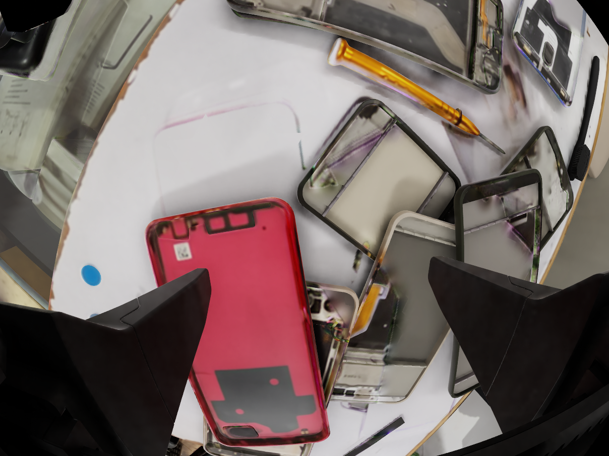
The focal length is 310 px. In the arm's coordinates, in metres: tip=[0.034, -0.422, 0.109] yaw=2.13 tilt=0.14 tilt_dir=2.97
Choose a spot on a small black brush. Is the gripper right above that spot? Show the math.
Small black brush: pixel (580, 162)
Where the gripper would land: (304, 243)
Offset right in the image: about 0.217 m
Offset up in the image: about 0.045 m
Image right, in the arm's axes = (cos(yaw), sin(yaw)) = (cos(2.13), sin(2.13)) = (-0.531, 0.848)
Image up, in the arm's axes = (-sin(yaw), cos(yaw)) = (-0.848, -0.531)
Move = offset right * image right + offset up * image up = 0.217 * (-0.531, 0.848) + 0.045 * (-0.848, -0.531) = (-0.153, 0.160) m
Target = tip + move = (0.034, -0.422) + (-0.153, 0.160) = (-0.119, -0.262) m
Distance to move = sqrt((-0.153)^2 + 0.160^2) = 0.221 m
Lined up (within 0.02 m)? 0.221 >= 0.02, so no
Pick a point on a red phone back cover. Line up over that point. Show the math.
Red phone back cover: pixel (245, 394)
Where the gripper would land: (304, 243)
Offset right in the image: about -0.039 m
Offset up in the image: about -0.091 m
Image right, in the arm's axes = (cos(yaw), sin(yaw)) = (cos(2.13), sin(2.13)) = (-0.531, 0.848)
Image up, in the arm's axes = (-sin(yaw), cos(yaw)) = (-0.848, -0.531)
Move = offset right * image right + offset up * image up = -0.039 * (-0.531, 0.848) + (-0.091) * (-0.848, -0.531) = (0.098, 0.015) m
Target = tip + move = (0.034, -0.422) + (0.098, 0.015) = (0.132, -0.407) m
Distance to move = sqrt(0.098^2 + 0.015^2) = 0.099 m
Already lined up (within 0.02 m)? 0.099 >= 0.02, so no
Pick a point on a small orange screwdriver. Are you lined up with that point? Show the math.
Small orange screwdriver: pixel (362, 65)
Where the gripper would land: (304, 243)
Offset right in the image: about 0.032 m
Offset up in the image: about 0.091 m
Image right, in the arm's axes = (cos(yaw), sin(yaw)) = (cos(2.13), sin(2.13)) = (-0.531, 0.848)
Image up, in the arm's axes = (-sin(yaw), cos(yaw)) = (-0.848, -0.531)
Move = offset right * image right + offset up * image up = 0.032 * (-0.531, 0.848) + 0.091 * (-0.848, -0.531) = (-0.094, -0.021) m
Target = tip + move = (0.034, -0.422) + (-0.094, -0.021) = (-0.060, -0.443) m
Distance to move = sqrt((-0.094)^2 + (-0.021)^2) = 0.096 m
Lined up (within 0.02 m)? 0.096 >= 0.02, so no
